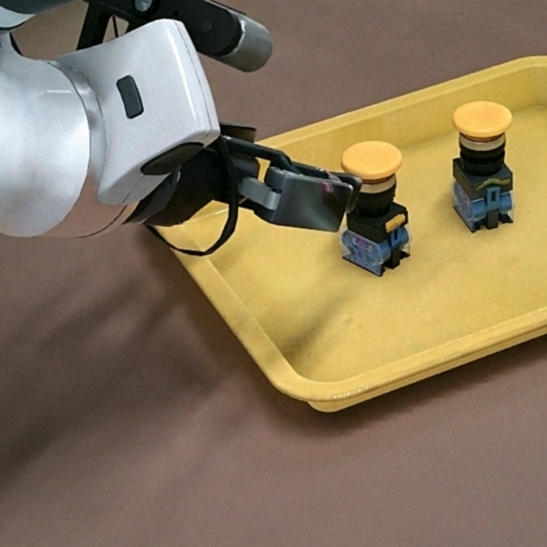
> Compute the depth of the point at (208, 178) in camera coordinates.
98.0 cm
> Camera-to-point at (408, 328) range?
113.8 cm
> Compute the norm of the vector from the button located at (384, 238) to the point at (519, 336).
12.7 cm
